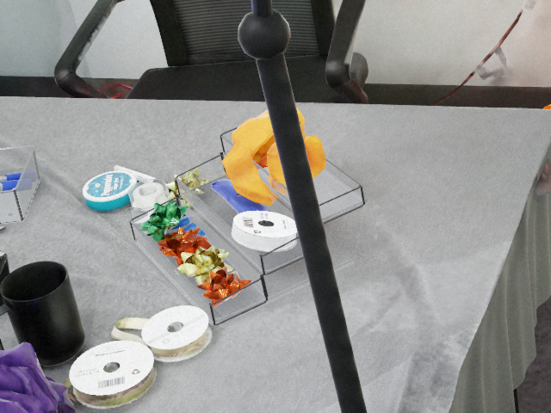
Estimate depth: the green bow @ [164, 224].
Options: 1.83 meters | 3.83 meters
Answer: 1.83 meters
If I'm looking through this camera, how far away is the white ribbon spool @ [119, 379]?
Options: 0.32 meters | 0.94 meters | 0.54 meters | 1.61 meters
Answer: 1.61 meters
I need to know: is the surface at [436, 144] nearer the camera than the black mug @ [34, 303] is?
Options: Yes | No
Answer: No
